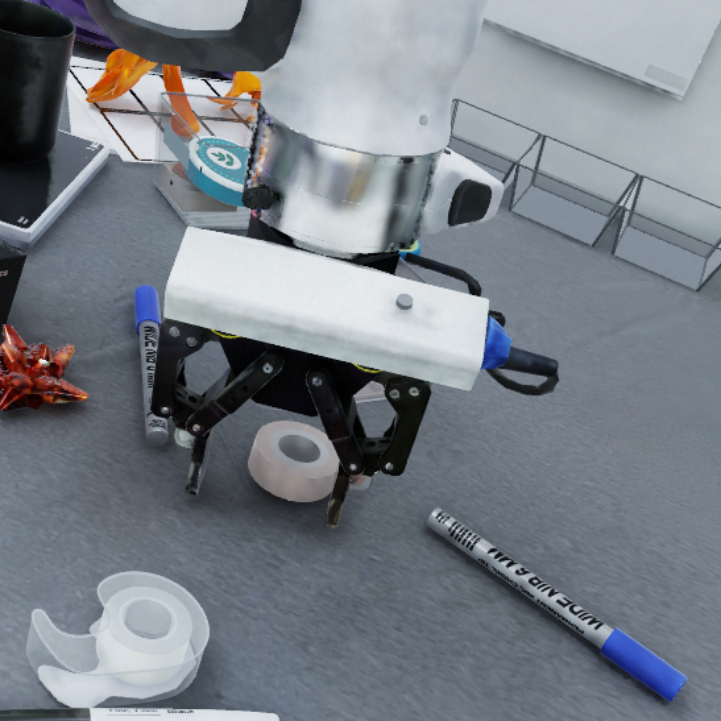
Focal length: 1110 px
In the comparison between the marker at (551, 597) and the clear tape at (164, 632), the closer to the camera is the clear tape.
Measured in 3D, the distance from the clear tape at (164, 632) to the clear compartment organizer at (699, 248) is 29.5 inches.
Measured from the camera, the clear compartment organizer at (699, 248) is 42.3 inches away.
